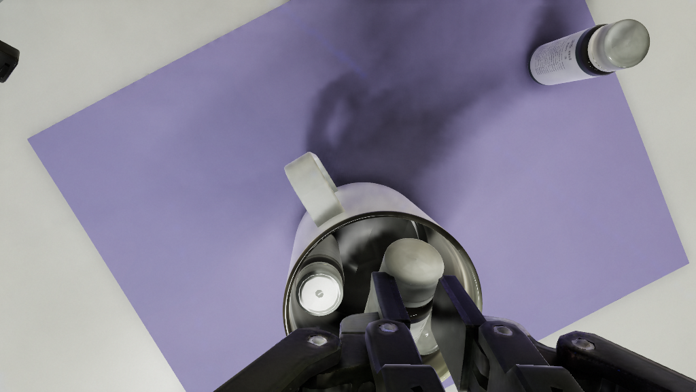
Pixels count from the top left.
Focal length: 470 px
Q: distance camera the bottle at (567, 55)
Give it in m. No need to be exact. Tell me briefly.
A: Approximately 0.24 metres.
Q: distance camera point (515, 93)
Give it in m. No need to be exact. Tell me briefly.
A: Approximately 0.29 metres.
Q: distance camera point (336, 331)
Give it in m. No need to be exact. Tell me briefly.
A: Approximately 0.26 metres.
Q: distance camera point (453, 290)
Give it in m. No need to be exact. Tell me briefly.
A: Approximately 0.15 metres.
